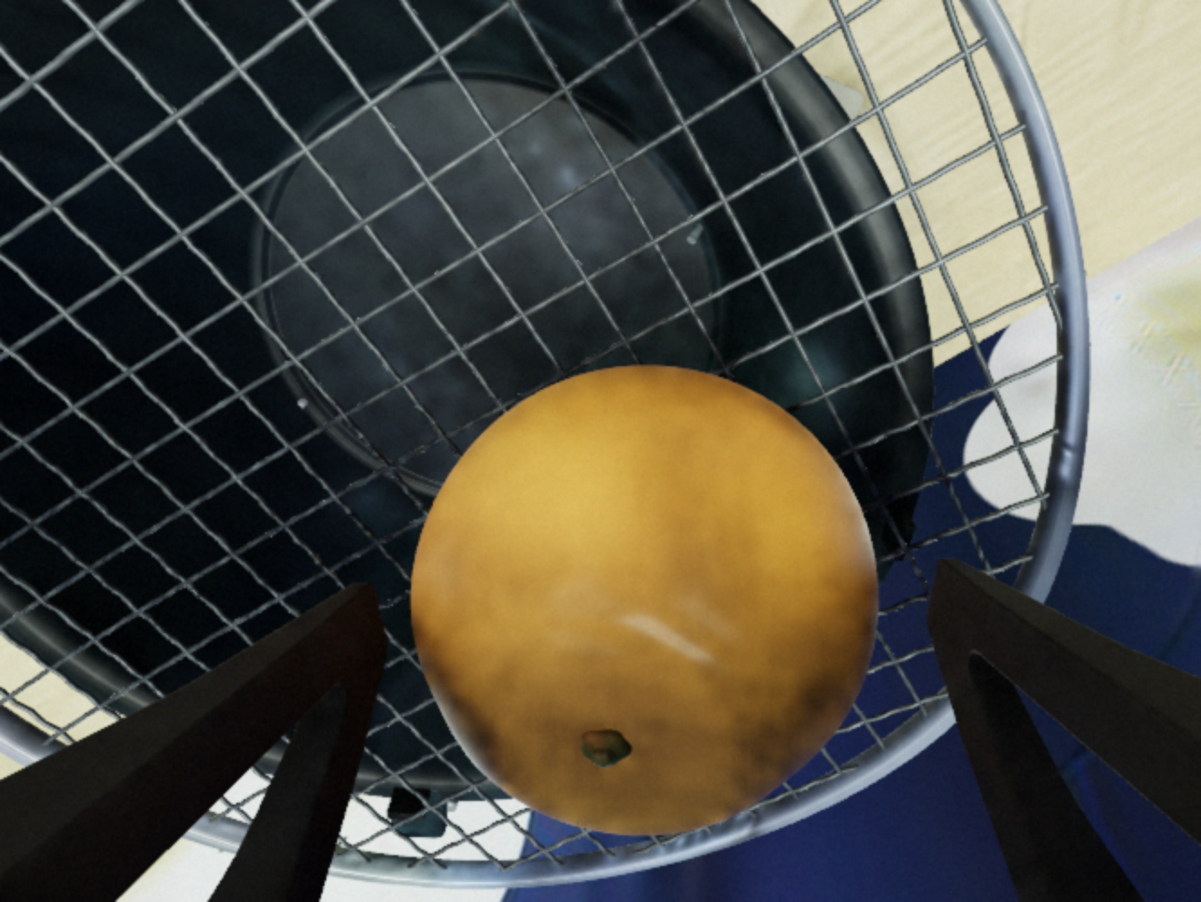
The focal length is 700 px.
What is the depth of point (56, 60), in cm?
10.8
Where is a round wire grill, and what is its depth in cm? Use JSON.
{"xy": [1063, 251], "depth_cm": 11.6}
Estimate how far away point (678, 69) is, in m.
0.148
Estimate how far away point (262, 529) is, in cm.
22.2
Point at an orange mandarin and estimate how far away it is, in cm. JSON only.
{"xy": [559, 599], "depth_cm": 8.5}
